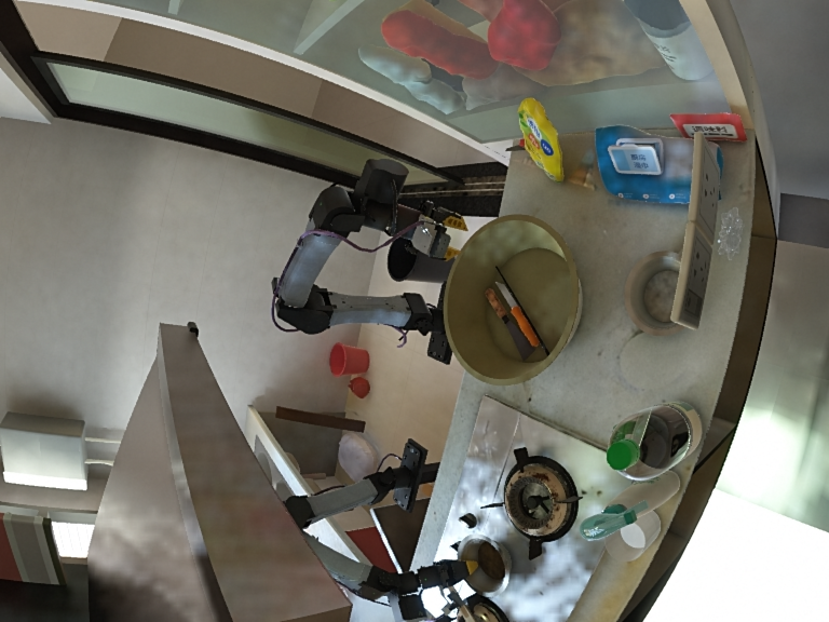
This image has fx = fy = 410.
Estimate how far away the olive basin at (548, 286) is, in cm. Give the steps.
Physical size ≈ 34.3 cm
Opposite edges: (513, 215), (513, 385)
Size in the image = 385 − 215 = 170 px
Depth = focal length × physical size ÷ size in the image = 410 × 34.3 ÷ 170 = 82.7 cm
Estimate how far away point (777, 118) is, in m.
0.61
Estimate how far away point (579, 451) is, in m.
0.72
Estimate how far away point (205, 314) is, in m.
2.20
